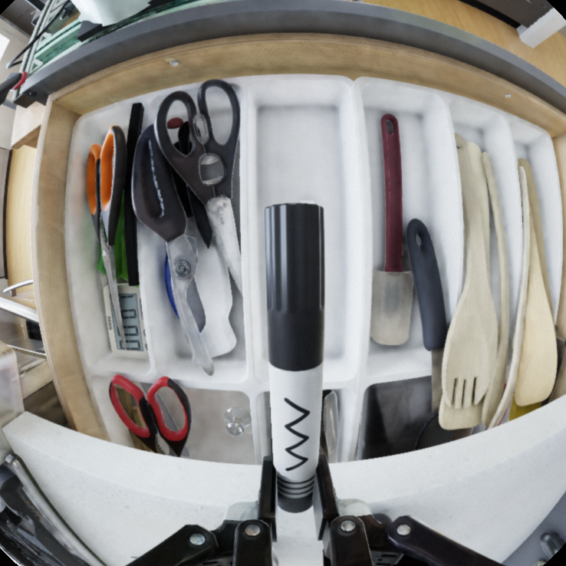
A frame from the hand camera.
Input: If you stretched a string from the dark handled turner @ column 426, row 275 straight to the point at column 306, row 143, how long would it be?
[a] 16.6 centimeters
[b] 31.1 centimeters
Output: a
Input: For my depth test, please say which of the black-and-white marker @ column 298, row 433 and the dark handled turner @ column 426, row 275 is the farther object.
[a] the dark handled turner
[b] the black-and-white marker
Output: a
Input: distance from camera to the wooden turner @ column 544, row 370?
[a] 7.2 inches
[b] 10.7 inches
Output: a
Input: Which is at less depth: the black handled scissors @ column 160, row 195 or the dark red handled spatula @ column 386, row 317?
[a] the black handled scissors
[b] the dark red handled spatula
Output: a
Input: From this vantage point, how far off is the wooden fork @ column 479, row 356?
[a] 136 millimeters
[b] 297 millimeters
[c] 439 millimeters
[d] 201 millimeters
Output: d
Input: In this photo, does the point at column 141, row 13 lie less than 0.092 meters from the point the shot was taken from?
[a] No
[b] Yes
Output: a
